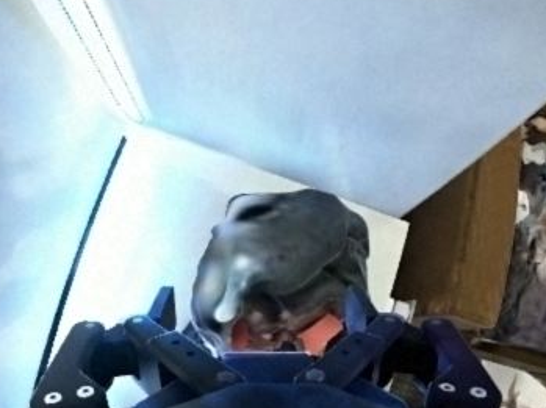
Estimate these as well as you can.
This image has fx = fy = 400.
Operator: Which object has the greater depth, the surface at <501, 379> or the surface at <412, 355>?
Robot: surface at <501, 379>
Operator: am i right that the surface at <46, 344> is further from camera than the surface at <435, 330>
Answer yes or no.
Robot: Yes
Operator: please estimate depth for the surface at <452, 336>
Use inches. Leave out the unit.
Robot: 5.3
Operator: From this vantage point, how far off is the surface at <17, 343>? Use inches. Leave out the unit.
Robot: 14.3
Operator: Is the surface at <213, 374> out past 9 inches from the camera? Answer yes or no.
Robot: No
